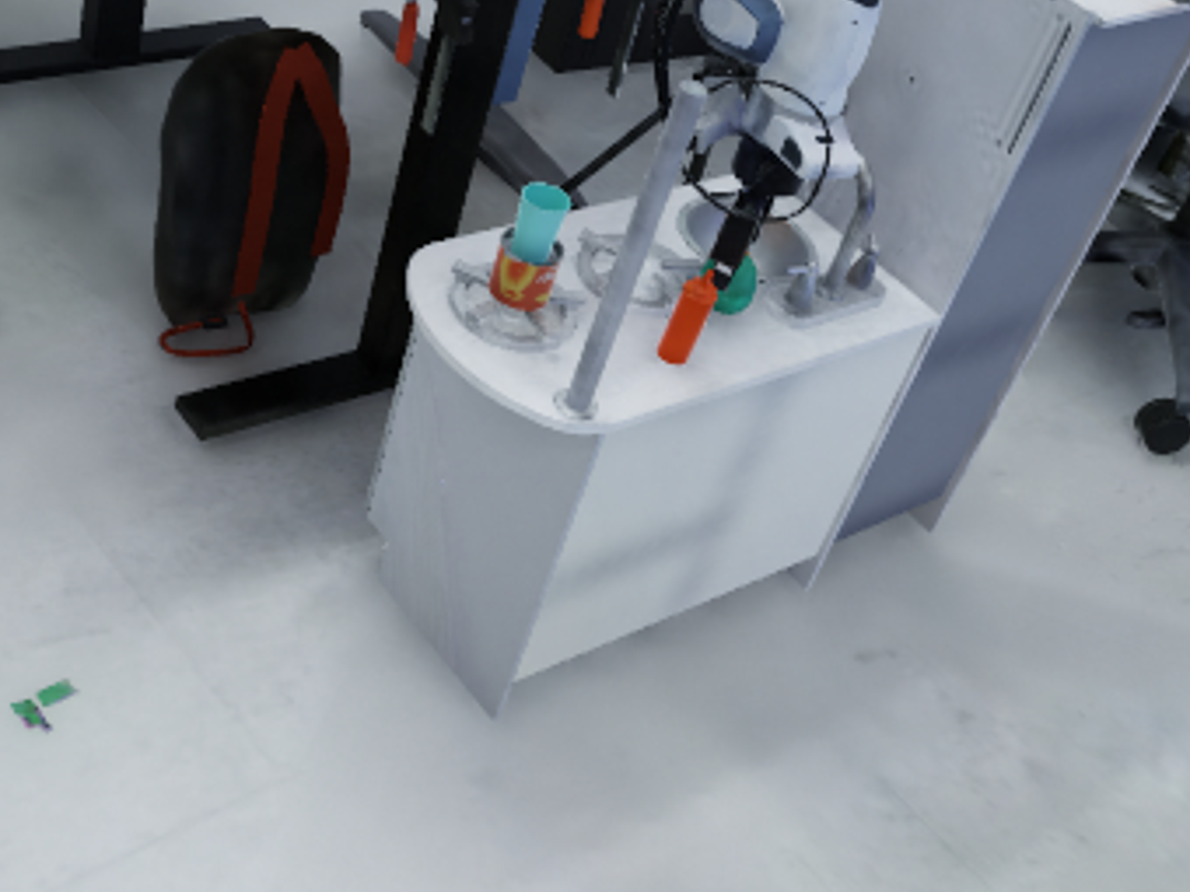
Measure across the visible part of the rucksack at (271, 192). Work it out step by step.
Real span: about 24.5 cm
Edges: (158, 192), (346, 192)
Span in the image = 346 - 158 = 188 px
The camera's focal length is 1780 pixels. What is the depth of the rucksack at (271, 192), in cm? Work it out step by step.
Distance from the camera = focal length * real span / span in the image = 1780 * 24.5 / 188 = 232.0 cm
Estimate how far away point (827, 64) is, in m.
1.664
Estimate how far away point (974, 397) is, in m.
2.205
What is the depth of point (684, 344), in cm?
175.8
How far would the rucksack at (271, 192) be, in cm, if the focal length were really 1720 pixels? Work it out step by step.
Distance from the camera = focal length * real span / span in the image = 1720 * 24.5 / 188 = 224.1 cm
